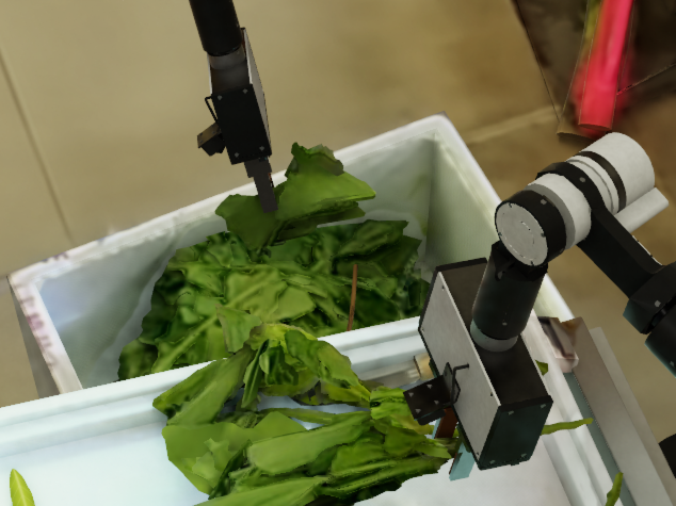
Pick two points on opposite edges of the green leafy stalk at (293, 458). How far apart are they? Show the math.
Real size ≈ 19.6 cm
Edge pixels: (188, 479), (424, 434)
Apparent size = √((424 - 188)² + (479 - 434)²) = 240 px
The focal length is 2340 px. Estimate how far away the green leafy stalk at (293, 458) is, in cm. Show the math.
Depth = focal length · real size / apparent size = 2340 · 19.6 / 240 = 191.1 cm
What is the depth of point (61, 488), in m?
2.01
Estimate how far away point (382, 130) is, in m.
3.31
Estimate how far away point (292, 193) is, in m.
2.50
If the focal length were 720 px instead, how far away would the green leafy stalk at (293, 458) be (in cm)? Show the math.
Depth = focal length · real size / apparent size = 720 · 19.6 / 240 = 58.8 cm
